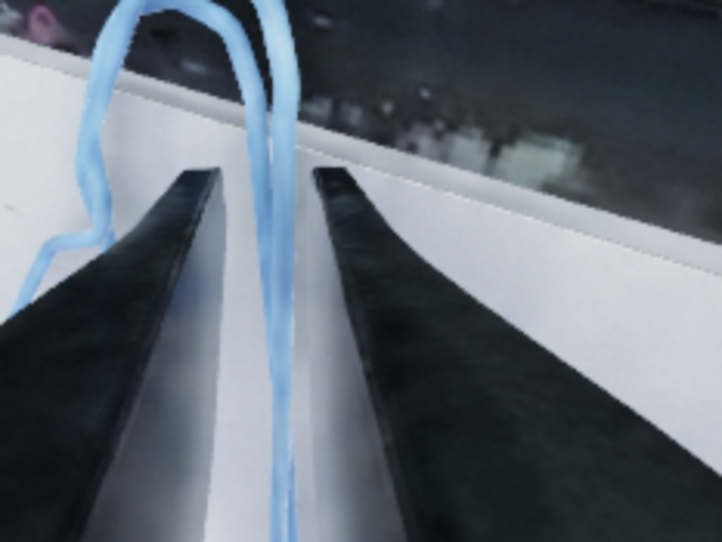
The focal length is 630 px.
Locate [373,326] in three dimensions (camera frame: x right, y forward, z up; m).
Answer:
(0.000, 0.051, -0.003)

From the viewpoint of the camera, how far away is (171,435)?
0.182 feet

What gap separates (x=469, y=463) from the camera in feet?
0.129

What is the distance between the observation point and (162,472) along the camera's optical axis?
0.171 ft

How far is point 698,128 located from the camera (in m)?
0.113

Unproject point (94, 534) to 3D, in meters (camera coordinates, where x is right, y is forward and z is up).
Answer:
(-0.015, 0.035, -0.013)

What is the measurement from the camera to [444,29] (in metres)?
0.115

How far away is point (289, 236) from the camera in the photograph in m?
0.106

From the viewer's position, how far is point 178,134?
0.429ft

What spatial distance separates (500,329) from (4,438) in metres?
0.035

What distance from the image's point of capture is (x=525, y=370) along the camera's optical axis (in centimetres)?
4.8

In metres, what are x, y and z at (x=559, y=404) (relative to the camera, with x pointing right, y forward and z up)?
(0.012, 0.045, -0.007)

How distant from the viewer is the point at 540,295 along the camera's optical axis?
12.5 cm
